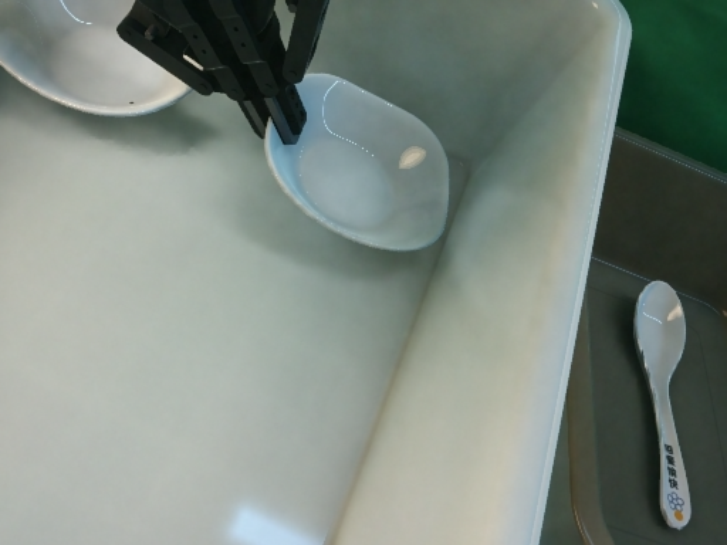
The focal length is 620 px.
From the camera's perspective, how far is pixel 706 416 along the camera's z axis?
0.411 meters

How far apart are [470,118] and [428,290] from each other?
13.6cm

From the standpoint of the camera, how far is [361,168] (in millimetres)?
422

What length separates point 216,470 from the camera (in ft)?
0.998

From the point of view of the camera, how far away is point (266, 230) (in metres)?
0.384

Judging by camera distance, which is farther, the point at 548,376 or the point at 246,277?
the point at 246,277

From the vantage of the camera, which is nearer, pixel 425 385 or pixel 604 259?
pixel 425 385

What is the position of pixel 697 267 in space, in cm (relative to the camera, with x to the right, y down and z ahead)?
(25.1, -0.4, 46.4)

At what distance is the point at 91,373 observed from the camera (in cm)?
30.9

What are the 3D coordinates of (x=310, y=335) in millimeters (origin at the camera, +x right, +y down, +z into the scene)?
(-31, 36, 357)

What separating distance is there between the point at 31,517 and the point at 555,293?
243 millimetres

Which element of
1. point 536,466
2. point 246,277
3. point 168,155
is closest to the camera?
point 536,466

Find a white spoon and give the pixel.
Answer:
(663, 329)

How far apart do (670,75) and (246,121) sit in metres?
0.293

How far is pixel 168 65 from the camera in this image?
0.351 m

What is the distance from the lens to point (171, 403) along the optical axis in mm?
313

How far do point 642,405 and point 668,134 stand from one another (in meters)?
0.202

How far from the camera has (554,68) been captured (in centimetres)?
39.2
